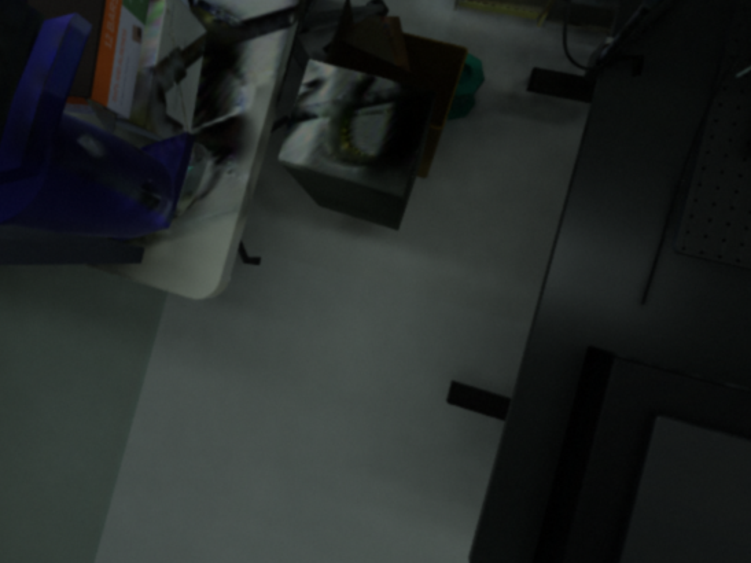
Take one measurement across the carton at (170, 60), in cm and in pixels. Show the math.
Actual size ≈ 22.5 cm
Edges: (150, 138), (185, 4)
Apparent size = √((185 − 150)² + (138 − 4)²) = 138 px
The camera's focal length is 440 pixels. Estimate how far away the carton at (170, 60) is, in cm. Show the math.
Distance = focal length × actual size / apparent size = 440 × 22.5 / 138 = 71.7 cm
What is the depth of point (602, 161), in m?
0.700
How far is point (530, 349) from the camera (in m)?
0.704
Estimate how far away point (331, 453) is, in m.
1.455
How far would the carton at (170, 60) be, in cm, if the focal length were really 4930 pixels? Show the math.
Distance = focal length × actual size / apparent size = 4930 × 22.5 / 138 = 803.8 cm
